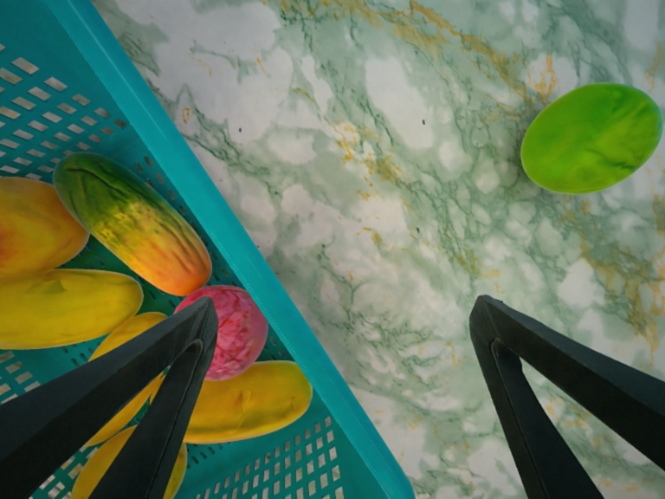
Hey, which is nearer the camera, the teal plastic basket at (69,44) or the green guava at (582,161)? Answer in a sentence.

The teal plastic basket is the nearer one.

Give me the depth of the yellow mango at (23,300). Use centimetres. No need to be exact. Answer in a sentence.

The yellow mango at (23,300) sits about 17 centimetres away.

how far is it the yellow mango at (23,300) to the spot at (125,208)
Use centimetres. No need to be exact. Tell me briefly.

Straight line: 9 centimetres.

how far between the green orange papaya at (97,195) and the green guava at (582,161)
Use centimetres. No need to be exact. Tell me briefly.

Roughly 32 centimetres.

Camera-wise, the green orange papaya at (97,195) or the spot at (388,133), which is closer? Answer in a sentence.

The green orange papaya at (97,195) is the nearer one.

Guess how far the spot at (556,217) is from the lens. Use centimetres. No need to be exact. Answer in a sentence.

Its depth is about 24 centimetres.

